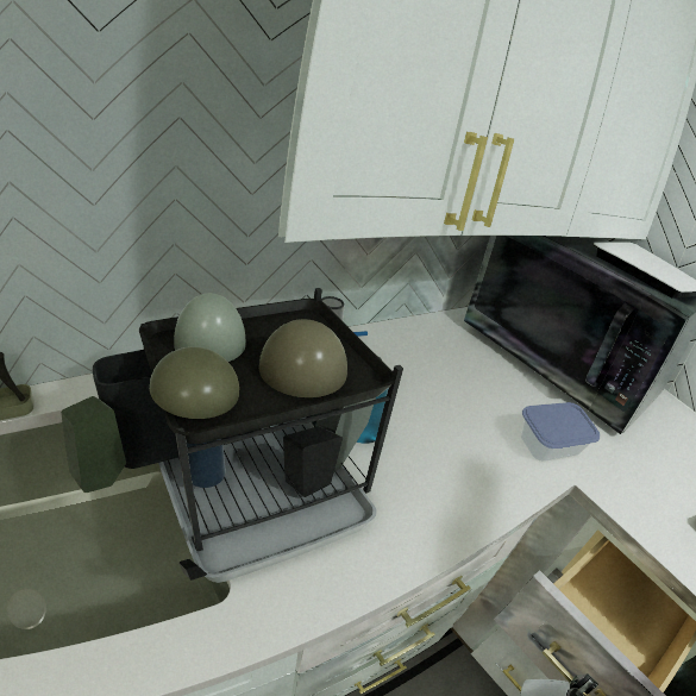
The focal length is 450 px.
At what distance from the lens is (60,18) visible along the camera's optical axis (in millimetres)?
458

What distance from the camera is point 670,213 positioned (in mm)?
1007

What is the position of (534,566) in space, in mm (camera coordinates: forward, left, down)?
(919, -436, 522)

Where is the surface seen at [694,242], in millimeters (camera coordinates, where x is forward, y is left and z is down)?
(963, -951, -293)

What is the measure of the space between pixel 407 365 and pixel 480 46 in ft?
2.285

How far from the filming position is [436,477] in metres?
0.752

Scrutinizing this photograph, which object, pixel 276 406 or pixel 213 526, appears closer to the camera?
pixel 276 406

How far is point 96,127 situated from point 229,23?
0.277m

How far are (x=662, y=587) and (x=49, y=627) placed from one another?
1.154 meters

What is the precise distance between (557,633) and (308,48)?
943 mm

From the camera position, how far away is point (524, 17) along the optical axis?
1.643ft

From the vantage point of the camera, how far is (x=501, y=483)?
0.755 m

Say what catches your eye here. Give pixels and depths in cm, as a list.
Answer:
- white tray (622, 255): 90.0 cm
- brown bowl (305, 353): 51.2 cm
- black microwave (591, 325): 89.8 cm
- dish rack (227, 535): 57.6 cm
- olive-green bowl (200, 377): 45.4 cm

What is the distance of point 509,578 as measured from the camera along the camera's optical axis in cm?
99.6

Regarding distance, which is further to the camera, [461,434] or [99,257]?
[461,434]

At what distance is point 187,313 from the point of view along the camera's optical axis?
534 millimetres

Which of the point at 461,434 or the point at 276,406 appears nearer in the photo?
the point at 276,406

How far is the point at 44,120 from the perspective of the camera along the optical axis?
1.771 ft
